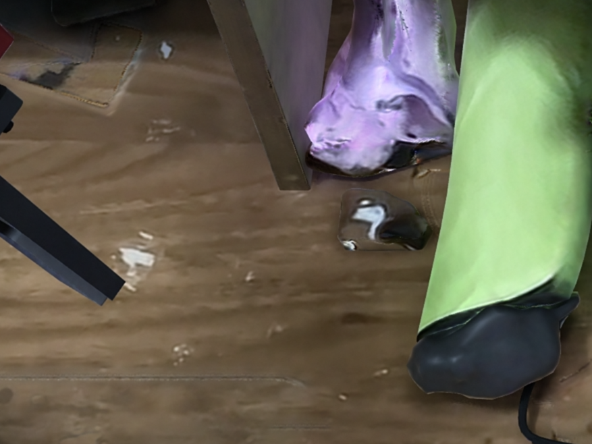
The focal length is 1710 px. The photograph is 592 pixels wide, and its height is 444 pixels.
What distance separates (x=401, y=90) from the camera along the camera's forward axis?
2.328ft

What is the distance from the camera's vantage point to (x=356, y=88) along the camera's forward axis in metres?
0.702

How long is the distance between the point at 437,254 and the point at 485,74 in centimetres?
8.0

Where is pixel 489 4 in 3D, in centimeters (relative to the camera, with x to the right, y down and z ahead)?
(8.2, -9.2, 72.3)

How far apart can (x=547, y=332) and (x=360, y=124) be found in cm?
12.3

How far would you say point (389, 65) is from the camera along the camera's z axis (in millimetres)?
705

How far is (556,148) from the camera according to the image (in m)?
0.681

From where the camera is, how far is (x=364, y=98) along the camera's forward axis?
703 millimetres

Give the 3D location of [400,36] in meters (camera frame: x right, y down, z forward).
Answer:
(0.044, -0.077, 0.714)

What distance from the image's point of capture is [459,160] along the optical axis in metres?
0.697

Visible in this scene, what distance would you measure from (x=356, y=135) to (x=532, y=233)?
9.9 centimetres

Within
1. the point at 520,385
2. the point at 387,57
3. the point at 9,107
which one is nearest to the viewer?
the point at 9,107

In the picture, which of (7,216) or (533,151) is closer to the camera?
(7,216)

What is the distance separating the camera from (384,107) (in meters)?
0.711

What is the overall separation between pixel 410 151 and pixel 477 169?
0.181 feet

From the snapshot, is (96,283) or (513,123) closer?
(96,283)

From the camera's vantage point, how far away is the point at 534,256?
0.655 metres
